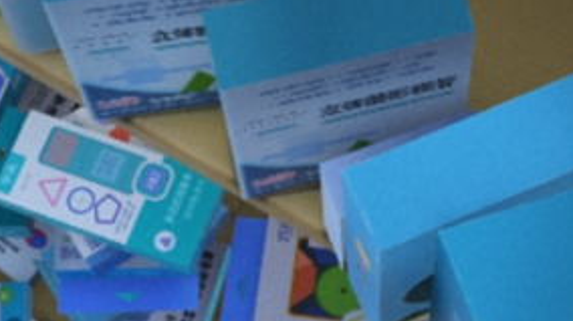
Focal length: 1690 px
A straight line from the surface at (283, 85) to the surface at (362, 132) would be eleven centimetres long.
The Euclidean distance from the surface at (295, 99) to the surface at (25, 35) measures twenty-five centimetres.
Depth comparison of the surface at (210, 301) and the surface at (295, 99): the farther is the surface at (210, 301).
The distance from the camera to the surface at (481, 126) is ninety-six centimetres.
